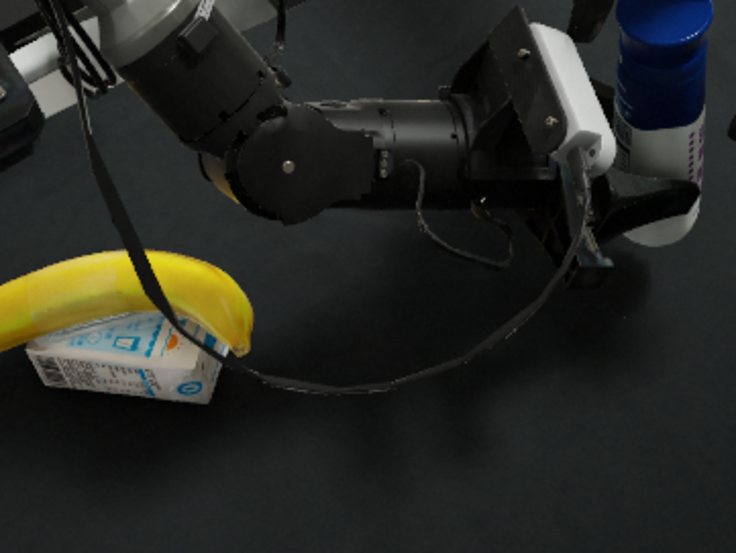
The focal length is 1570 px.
In this image, the depth of the yellow banana located at (3, 327) is roughly 91.3 centimetres.
The z-distance from the camera to the spot at (698, 366) is 90.5 centimetres.
In the depth comparison of the spot at (302, 62) and the spot at (310, 525), the closer one is the spot at (310, 525).
The spot at (7, 264) appears at a camera distance of 102.4 centimetres.
